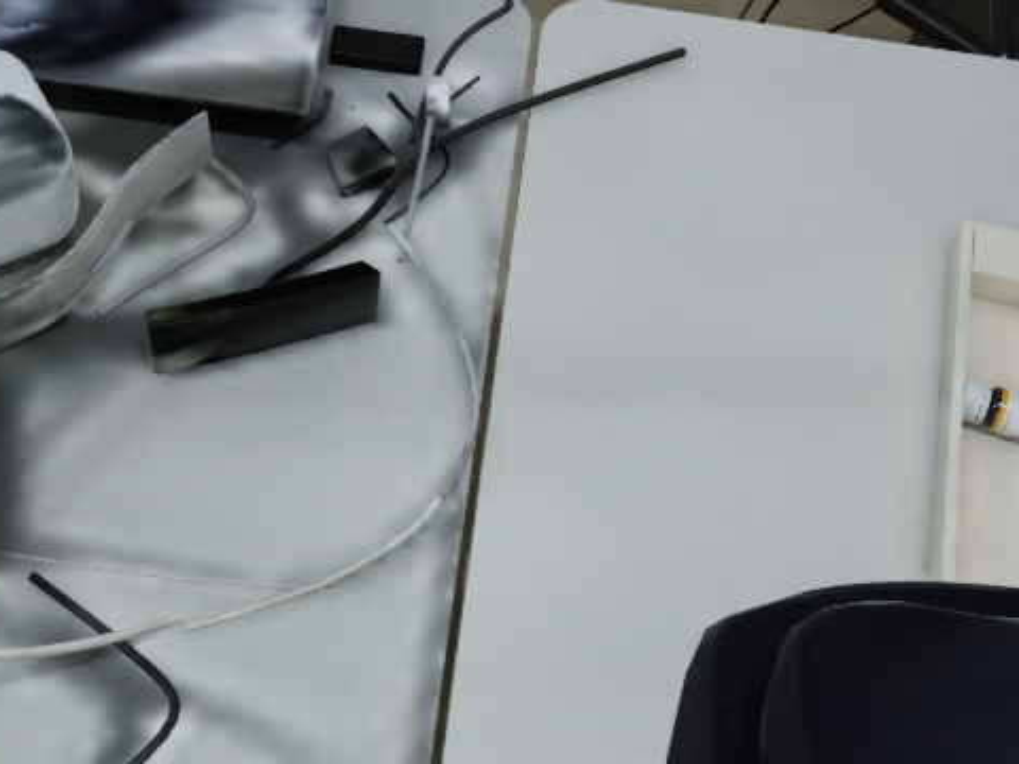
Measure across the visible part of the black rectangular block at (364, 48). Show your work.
True span ~ 5.7 cm
Opposite edges: (329, 44), (422, 56)
Apparent span = sqrt((422 - 329)**2 + (56 - 44)**2) = 94 px
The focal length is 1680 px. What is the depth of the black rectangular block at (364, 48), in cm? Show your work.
Depth = focal length * true span / apparent span = 1680 * 5.7 / 94 = 101.9 cm
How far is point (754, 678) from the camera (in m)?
0.438
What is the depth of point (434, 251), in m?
0.961
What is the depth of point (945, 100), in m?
1.039
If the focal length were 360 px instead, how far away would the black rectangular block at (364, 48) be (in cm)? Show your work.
Depth = focal length * true span / apparent span = 360 * 5.7 / 94 = 21.8 cm
